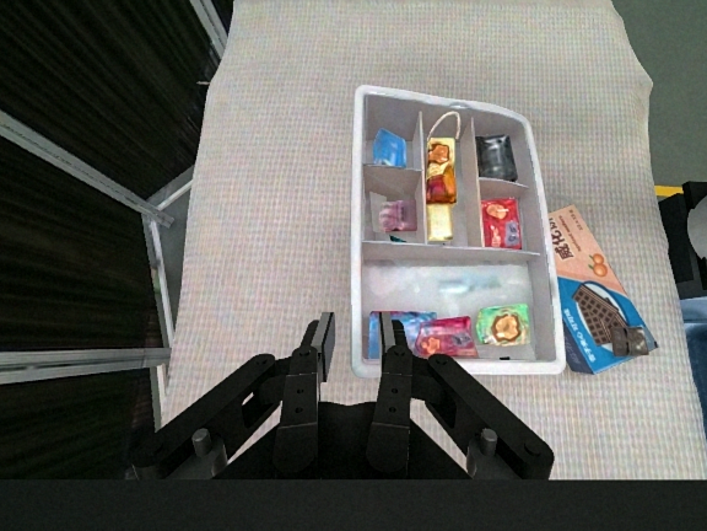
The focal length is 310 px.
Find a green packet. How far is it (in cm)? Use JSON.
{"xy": [503, 325], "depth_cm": 24.0}
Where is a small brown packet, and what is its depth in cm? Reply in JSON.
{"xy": [651, 347], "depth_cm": 38.7}
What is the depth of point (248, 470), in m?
0.093
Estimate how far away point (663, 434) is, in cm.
40.6
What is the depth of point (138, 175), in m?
1.003
